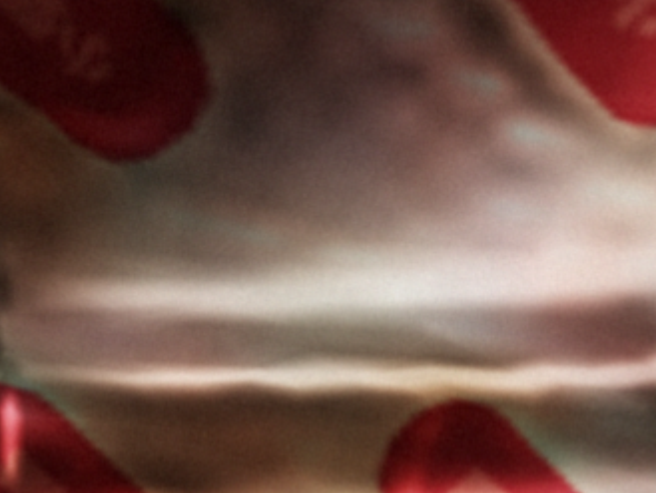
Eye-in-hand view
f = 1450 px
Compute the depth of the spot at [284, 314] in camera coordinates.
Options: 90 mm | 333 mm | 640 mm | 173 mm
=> 90 mm
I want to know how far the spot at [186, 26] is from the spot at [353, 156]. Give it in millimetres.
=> 13 mm
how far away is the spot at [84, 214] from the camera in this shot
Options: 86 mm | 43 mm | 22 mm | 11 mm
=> 86 mm
